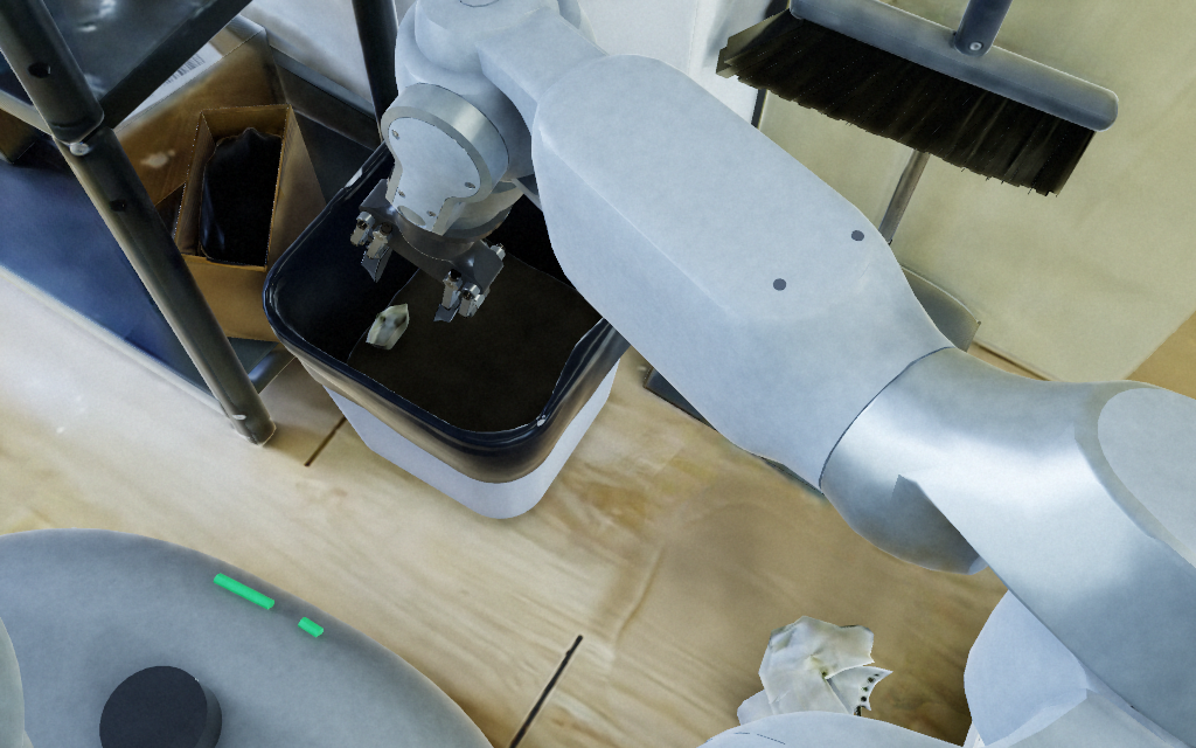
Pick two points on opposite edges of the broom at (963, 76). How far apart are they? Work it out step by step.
Physical size ≈ 23.1 cm
Edges: (789, 8), (1102, 131)
Size in the image = sqrt((1102 - 789)^2 + (131 - 8)^2) = 336 px
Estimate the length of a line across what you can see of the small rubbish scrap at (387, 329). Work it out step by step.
Physical size ≈ 4.1 cm
Edges: (379, 348), (399, 305)
Size in the image = sqrt((399 - 379)^2 + (348 - 305)^2) = 47 px
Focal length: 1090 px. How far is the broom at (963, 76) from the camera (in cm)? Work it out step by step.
Distance = focal length * physical size / size in the image = 1090 * 23.1 / 336 = 74.9 cm
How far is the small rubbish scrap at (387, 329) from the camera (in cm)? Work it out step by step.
Distance = focal length * physical size / size in the image = 1090 * 4.1 / 47 = 95.1 cm
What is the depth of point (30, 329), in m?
1.075
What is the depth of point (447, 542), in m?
0.983
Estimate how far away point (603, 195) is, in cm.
40.2
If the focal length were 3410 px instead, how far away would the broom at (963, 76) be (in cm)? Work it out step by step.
Distance = focal length * physical size / size in the image = 3410 * 23.1 / 336 = 234.4 cm
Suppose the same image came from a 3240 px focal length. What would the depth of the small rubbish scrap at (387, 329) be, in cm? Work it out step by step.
Distance = focal length * physical size / size in the image = 3240 * 4.1 / 47 = 282.6 cm
